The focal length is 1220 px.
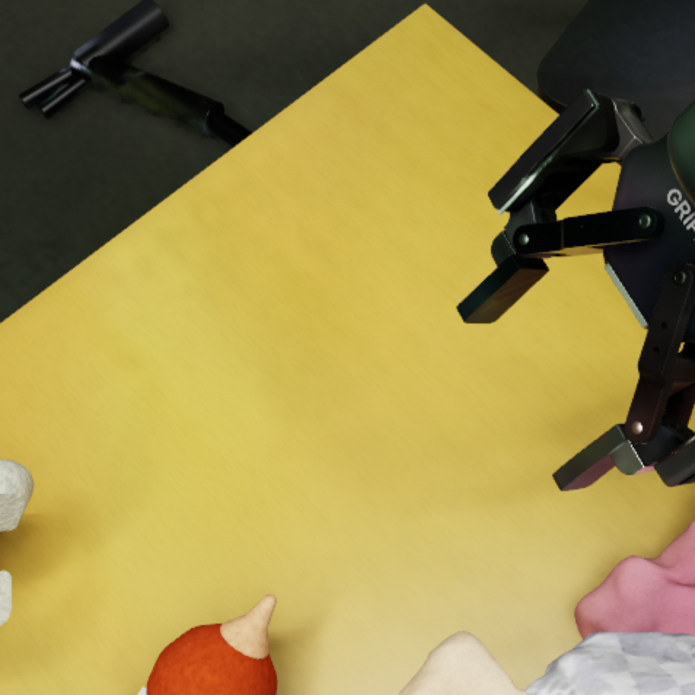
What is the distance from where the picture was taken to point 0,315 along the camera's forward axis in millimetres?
1638

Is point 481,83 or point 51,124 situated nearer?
point 481,83

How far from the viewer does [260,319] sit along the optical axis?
2.471 feet

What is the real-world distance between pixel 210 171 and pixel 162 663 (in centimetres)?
33.5

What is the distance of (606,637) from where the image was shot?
1.660 feet

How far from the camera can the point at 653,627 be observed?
61.7 centimetres

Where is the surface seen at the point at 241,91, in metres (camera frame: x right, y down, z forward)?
(-0.151, -0.364, 1.749)

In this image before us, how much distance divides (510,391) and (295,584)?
0.167 m

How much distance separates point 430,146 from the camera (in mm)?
793

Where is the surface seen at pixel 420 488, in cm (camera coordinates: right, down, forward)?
(4.1, 8.0, 69.3)

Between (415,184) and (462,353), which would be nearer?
(462,353)

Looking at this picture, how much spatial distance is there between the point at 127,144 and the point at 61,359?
3.364 ft

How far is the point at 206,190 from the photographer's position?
31.47 inches

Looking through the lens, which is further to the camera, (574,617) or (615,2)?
(615,2)

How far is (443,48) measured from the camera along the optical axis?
0.825m

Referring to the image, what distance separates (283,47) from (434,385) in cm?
115.7

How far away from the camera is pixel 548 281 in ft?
2.427
